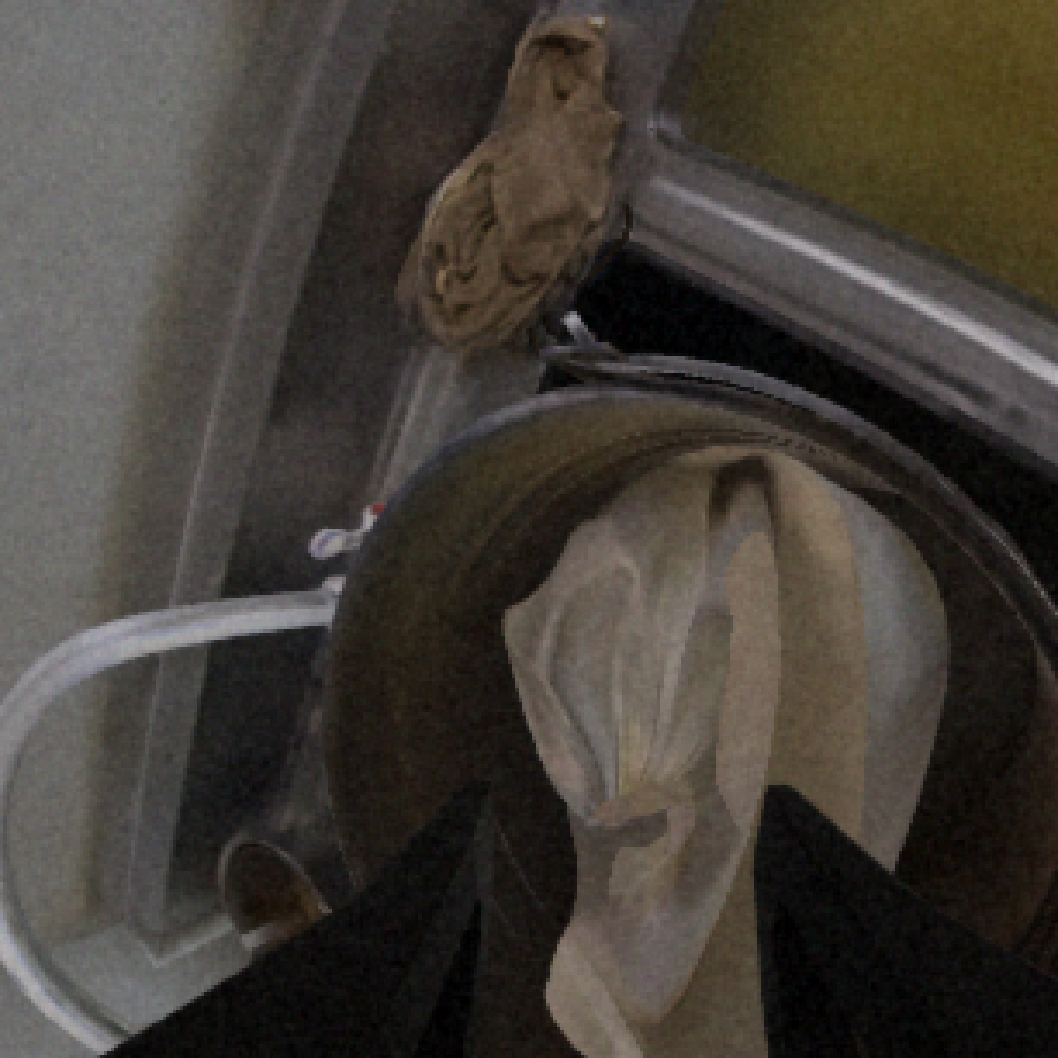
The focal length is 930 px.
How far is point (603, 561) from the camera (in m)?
0.356
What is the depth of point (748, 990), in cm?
19.4
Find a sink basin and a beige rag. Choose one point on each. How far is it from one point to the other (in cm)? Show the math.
Sink basin: at (693, 50), depth: about 40.3 cm
Beige rag: at (554, 191), depth: about 40.7 cm
Difference across the image: about 9.8 cm
Depth difference = 40.7 - 40.3 = 0.4 cm
Distance = sqrt(difference across the image^2 + depth difference^2) = sqrt(9.8^2 + 0.4^2) = 9.8 cm
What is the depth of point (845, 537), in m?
0.217
